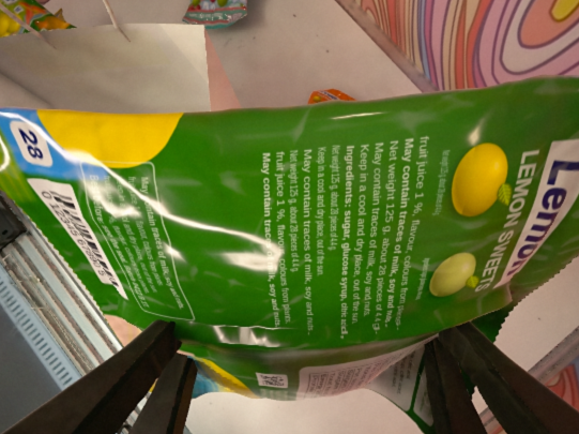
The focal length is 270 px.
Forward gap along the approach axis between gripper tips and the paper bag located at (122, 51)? That'd be 24.8 centimetres.
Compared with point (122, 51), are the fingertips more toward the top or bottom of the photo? The fingertips are nearer the bottom of the photo than point (122, 51).
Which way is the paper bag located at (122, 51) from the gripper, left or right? I'm going with left.
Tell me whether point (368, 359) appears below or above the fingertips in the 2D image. In the 2D image, point (368, 359) is below the fingertips.
